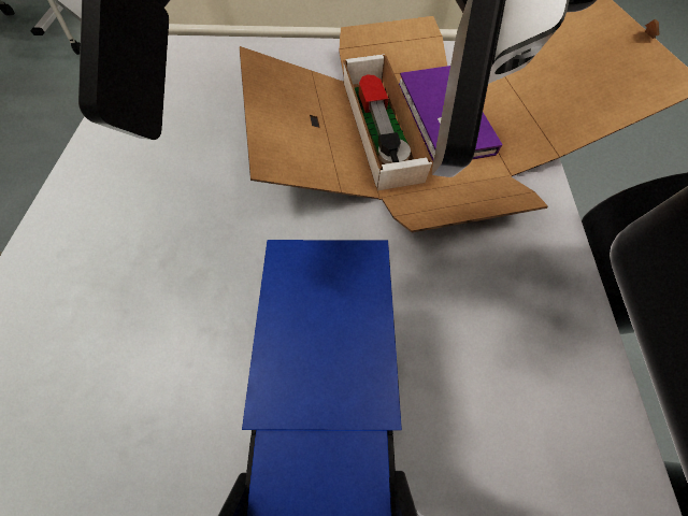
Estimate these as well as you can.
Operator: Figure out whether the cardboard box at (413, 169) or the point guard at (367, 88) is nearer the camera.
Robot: the cardboard box
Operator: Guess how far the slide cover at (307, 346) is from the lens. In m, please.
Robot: about 0.154 metres
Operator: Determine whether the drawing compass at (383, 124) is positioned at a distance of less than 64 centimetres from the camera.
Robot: yes
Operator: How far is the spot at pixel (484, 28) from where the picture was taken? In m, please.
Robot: about 0.062 metres
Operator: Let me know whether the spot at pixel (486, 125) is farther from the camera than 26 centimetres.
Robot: yes
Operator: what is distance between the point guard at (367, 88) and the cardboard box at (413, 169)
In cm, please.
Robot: about 13.9 centimetres
